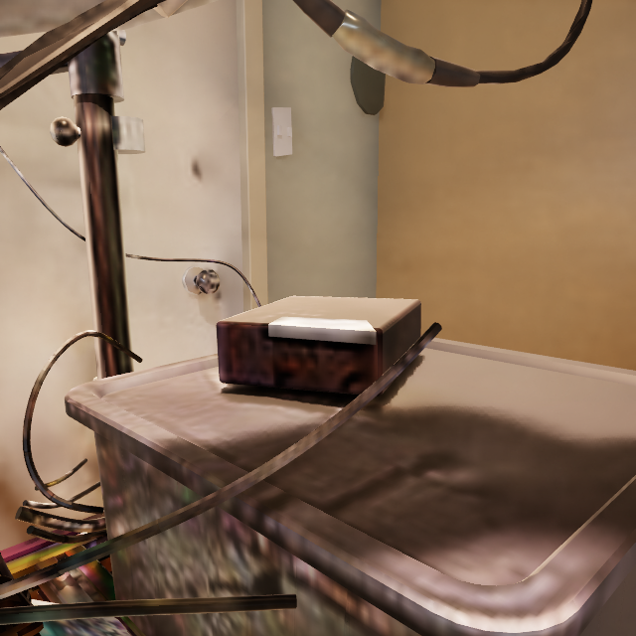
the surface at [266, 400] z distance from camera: 0.37 m
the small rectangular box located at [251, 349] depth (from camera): 0.37 m
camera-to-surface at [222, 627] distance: 0.29 m
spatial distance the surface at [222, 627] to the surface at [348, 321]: 0.19 m
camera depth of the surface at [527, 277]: 1.48 m
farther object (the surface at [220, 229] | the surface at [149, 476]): The surface at [220, 229]
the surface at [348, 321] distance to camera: 0.37 m
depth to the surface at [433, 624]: 0.17 m
